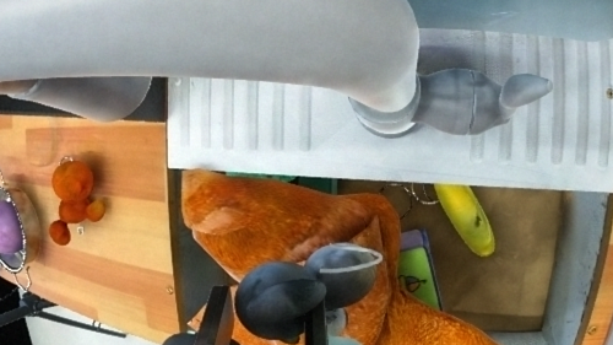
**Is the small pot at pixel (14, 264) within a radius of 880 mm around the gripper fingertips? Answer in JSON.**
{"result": true}

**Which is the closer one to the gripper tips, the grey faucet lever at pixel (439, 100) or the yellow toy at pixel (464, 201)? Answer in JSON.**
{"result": "grey faucet lever"}

